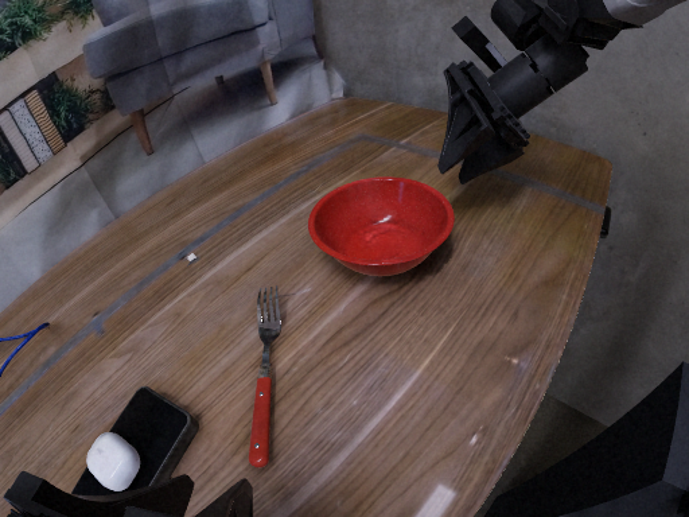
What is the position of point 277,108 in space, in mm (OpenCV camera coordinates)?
(-173, -389, 815)

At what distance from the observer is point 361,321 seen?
33.9cm

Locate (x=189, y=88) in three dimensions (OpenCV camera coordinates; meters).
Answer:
(-0.332, -0.364, 0.615)

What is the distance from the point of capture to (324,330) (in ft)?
1.103

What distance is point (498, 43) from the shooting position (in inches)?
21.81

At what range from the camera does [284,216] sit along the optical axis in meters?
0.494

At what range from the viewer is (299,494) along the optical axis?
219 mm

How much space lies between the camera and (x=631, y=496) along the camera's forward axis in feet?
0.631

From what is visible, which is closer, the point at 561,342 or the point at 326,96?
the point at 561,342

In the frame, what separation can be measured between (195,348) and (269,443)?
0.462 feet

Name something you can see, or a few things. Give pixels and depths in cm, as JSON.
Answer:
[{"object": "fork", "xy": [260, 454], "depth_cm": 23.6}, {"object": "red bowl", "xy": [397, 237], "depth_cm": 41.9}]

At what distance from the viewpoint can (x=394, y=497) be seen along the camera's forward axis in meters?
0.210

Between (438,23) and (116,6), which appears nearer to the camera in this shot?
(116,6)

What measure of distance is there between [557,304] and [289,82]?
798 millimetres

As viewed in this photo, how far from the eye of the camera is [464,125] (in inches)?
12.65

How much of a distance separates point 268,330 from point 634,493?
1.382 feet

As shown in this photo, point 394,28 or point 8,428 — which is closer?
point 8,428

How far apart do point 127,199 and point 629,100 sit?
100.9 centimetres
